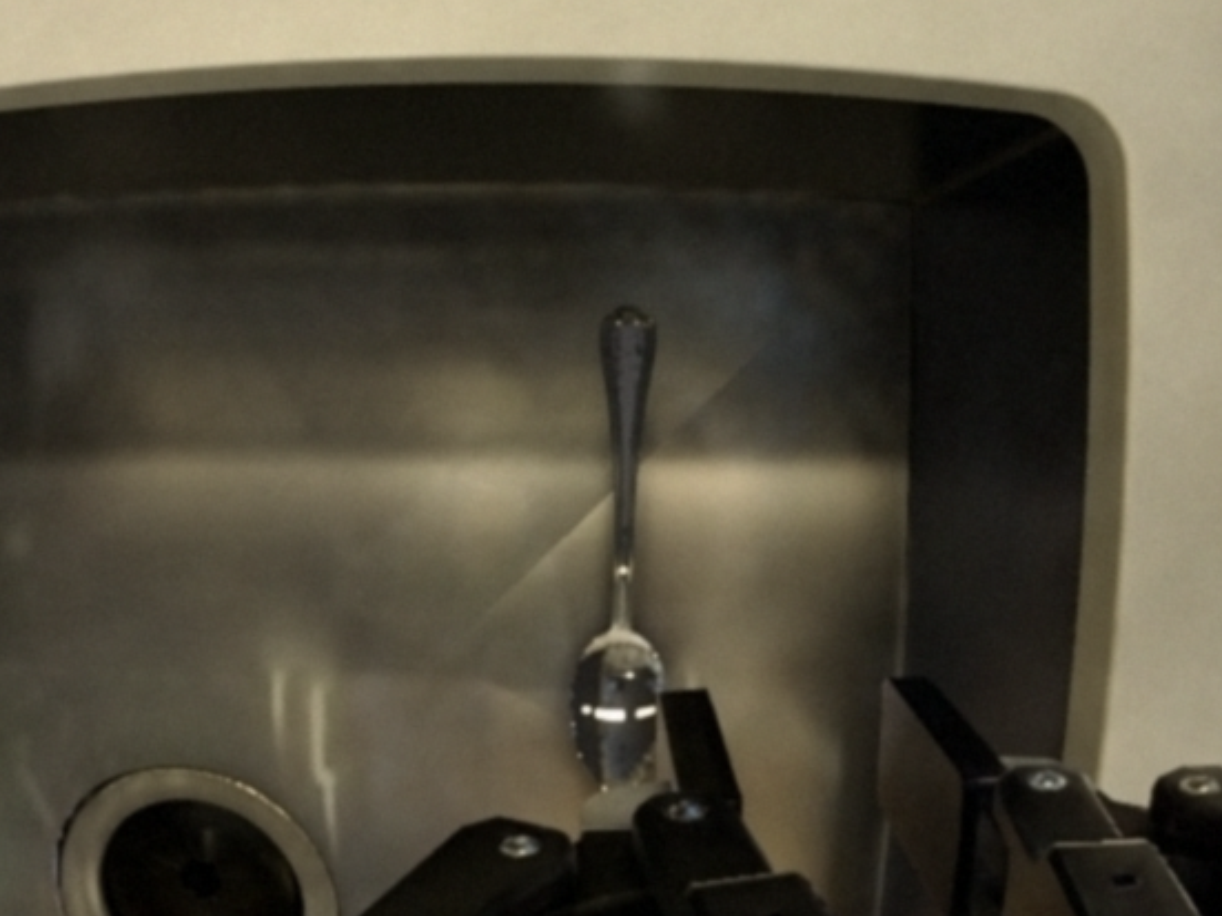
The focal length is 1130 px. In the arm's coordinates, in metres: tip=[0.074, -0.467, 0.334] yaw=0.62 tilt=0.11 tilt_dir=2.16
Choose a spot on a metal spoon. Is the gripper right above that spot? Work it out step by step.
Metal spoon: pixel (602, 735)
Where the gripper would land: (656, 540)
Gap right in the picture ≈ -0.022 m
Gap up in the picture ≈ -0.069 m
Picture right, in the arm's axes = (cos(yaw), sin(yaw)) = (cos(0.62), sin(0.62)) = (0.814, 0.581)
Picture up, in the arm's axes = (-sin(yaw), cos(yaw)) = (-0.581, 0.814)
Move = gap right * picture right + gap up * picture up = -0.022 * (0.814, 0.581) + (-0.069) * (-0.581, 0.814) = (0.022, -0.069) m
Goal = tip + move = (0.074, -0.467) + (0.022, -0.069) = (0.096, -0.536) m
Distance to move = sqrt(0.022^2 + (-0.069)^2) = 0.072 m
Lined up (within 0.02 m)? 0.072 >= 0.02, so no
